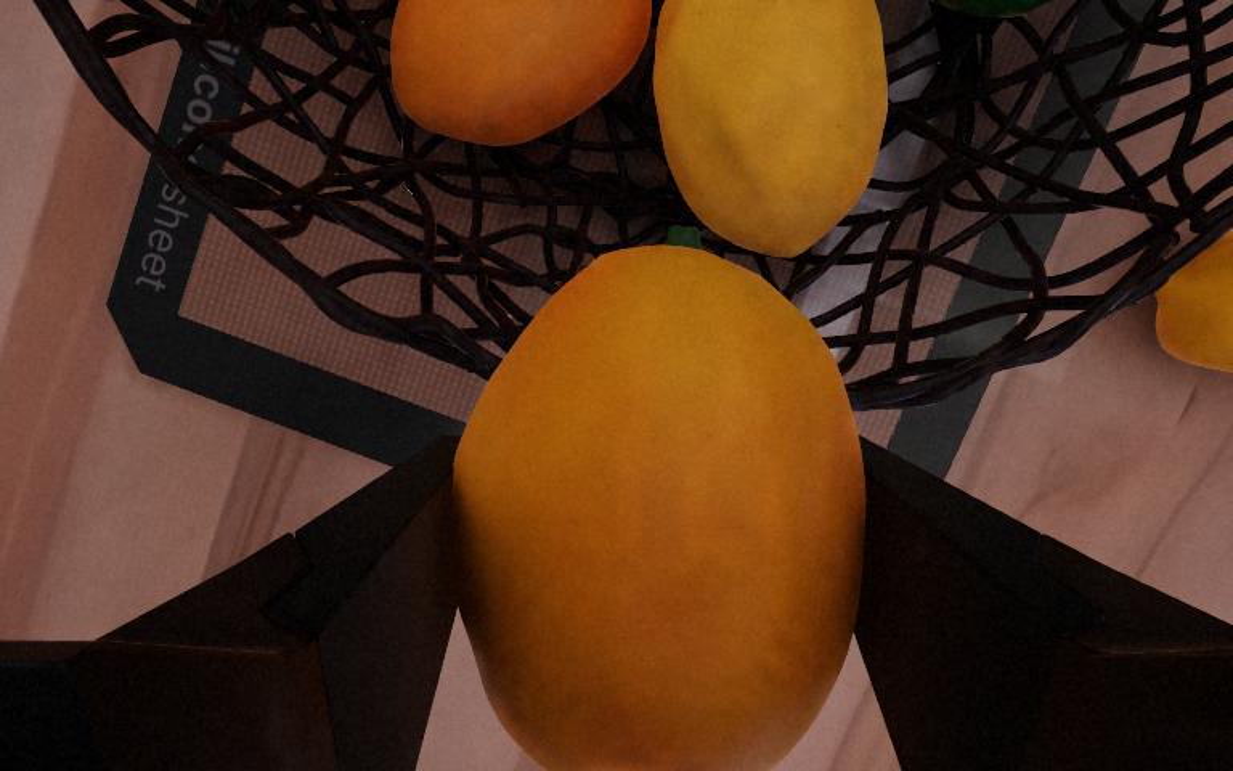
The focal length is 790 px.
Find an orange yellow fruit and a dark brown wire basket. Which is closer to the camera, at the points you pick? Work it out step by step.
Orange yellow fruit: at (667, 481), depth: about 7.5 cm
Dark brown wire basket: at (154, 28), depth: about 17.7 cm
Depths: 7.5 < 17.7
Closer to the camera: orange yellow fruit
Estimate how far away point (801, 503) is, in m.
0.078
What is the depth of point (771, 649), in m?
0.077
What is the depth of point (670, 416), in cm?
7.5
